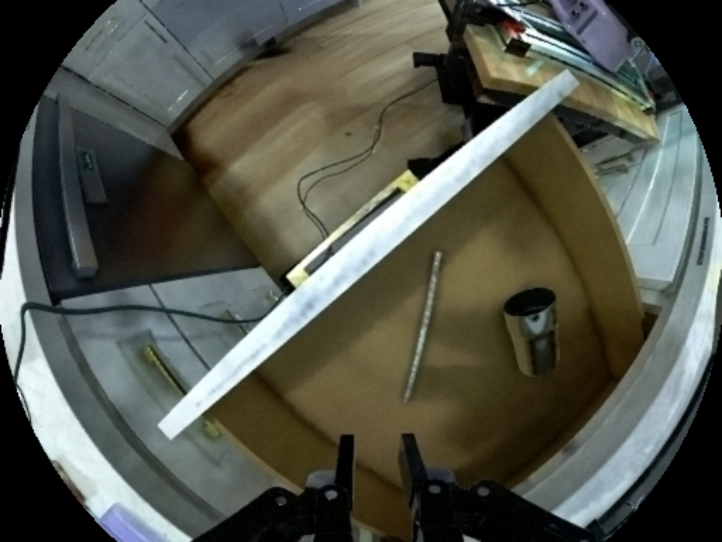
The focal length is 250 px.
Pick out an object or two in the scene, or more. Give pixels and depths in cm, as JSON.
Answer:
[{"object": "silver cup", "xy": [536, 347], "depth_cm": 22.7}, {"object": "straight silver rod", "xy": [415, 366], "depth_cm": 28.0}]

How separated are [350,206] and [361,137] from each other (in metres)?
0.31

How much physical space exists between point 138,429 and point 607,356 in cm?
71.4

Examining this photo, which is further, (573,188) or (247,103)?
(247,103)

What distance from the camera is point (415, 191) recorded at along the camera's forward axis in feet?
0.44

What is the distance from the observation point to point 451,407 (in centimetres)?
29.2

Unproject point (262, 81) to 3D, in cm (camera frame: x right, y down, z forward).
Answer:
(-49.0, -94.9, 93.8)

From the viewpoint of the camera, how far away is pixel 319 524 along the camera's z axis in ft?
0.17

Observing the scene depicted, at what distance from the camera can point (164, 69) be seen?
1.845 ft

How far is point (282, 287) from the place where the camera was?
1.01 m

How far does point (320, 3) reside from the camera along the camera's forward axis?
73.9 cm

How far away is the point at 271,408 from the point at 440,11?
194.1cm

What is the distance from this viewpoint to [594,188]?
0.546 ft

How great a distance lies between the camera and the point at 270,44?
2.949ft

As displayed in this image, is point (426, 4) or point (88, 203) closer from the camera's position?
point (88, 203)

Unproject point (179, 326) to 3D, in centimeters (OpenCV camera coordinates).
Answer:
(-30.6, 9.4, 34.1)

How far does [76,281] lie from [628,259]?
700mm

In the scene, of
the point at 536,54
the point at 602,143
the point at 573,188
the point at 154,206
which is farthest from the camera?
the point at 602,143
